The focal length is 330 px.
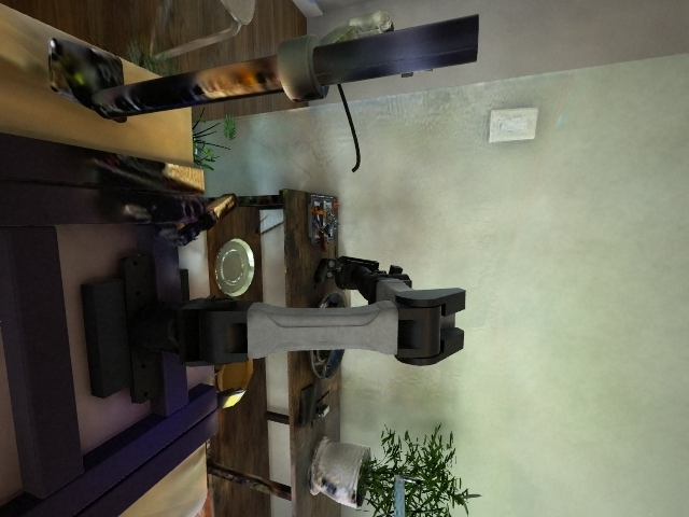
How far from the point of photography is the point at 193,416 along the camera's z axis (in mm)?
518

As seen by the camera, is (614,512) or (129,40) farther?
(129,40)

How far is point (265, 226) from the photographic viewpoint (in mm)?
1319

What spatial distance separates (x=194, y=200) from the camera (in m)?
0.506

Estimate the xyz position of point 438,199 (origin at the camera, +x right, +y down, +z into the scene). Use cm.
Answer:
(31.0, -19.3, 107.6)

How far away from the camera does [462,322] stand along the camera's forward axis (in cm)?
109.4

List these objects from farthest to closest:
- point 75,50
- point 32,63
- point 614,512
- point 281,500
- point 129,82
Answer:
1. point 281,500
2. point 614,512
3. point 129,82
4. point 75,50
5. point 32,63

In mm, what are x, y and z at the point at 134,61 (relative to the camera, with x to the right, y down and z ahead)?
(-794, -741, 1233)

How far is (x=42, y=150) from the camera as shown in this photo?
324 mm

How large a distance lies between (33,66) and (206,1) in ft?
5.261

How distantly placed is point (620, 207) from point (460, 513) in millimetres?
1144

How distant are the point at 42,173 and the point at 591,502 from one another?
153.2cm

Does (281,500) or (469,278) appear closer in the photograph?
(469,278)

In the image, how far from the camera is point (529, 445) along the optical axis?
1066mm

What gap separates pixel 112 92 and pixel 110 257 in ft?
0.658

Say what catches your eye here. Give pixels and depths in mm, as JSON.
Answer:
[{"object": "round dish", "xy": [229, 263], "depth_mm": 1142}, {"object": "wallet", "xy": [307, 408], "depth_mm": 953}, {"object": "potted plant", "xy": [338, 466], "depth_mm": 997}]

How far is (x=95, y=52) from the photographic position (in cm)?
39.7

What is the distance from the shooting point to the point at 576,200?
94.4 cm
